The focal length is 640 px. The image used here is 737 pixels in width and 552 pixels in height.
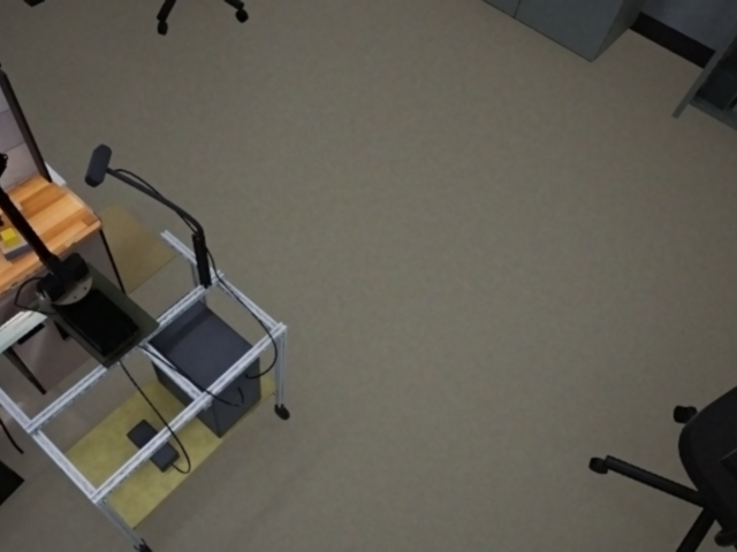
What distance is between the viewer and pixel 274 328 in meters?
1.486

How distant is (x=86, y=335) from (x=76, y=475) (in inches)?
11.26

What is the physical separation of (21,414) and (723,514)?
1.584 meters

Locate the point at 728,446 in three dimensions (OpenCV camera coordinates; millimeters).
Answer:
(869, 413, 1554)

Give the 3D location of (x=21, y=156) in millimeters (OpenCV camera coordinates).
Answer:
(-874, -300, 1586)

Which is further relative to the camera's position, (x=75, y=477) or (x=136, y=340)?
(x=136, y=340)

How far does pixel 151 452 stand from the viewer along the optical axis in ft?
4.263

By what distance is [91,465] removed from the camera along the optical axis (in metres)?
1.636

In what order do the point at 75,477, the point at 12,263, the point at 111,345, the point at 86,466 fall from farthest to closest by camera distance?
1. the point at 86,466
2. the point at 12,263
3. the point at 111,345
4. the point at 75,477

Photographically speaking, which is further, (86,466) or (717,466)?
(86,466)

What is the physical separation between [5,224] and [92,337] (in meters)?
0.473

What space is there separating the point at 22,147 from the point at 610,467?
184.5cm

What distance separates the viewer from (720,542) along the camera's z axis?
1.439 meters

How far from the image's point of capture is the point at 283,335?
1511 millimetres

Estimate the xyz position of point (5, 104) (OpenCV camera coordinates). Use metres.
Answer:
(-0.841, -0.398, 1.459)

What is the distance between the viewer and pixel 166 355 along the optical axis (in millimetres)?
1508

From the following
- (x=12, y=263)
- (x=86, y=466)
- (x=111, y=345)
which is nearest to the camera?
(x=111, y=345)

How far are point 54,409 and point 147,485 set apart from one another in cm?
41.3

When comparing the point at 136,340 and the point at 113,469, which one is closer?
the point at 136,340

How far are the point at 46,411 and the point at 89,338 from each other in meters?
0.169

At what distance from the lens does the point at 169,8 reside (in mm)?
2801

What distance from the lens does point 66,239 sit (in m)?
1.568

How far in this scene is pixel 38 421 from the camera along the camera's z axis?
1.301 meters
